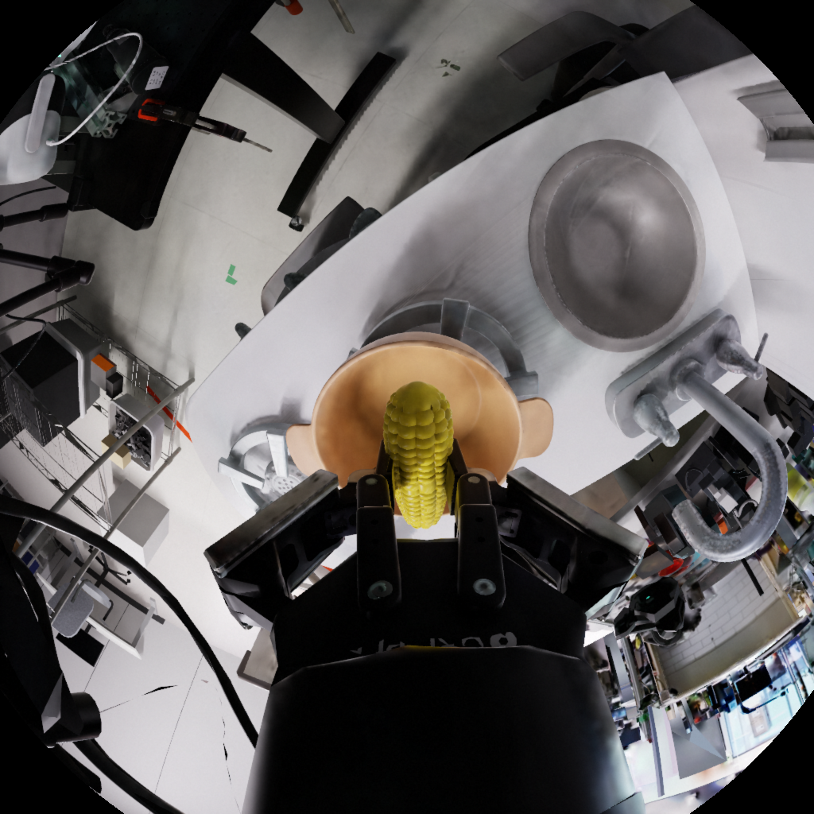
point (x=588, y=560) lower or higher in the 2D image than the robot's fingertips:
lower
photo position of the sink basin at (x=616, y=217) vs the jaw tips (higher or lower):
higher
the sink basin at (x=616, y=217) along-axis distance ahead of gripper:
11.4 centimetres
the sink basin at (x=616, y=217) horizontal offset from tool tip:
right by 17.6 centimetres
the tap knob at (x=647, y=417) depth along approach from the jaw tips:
4.6 centimetres
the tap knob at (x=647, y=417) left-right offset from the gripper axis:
right by 17.9 centimetres
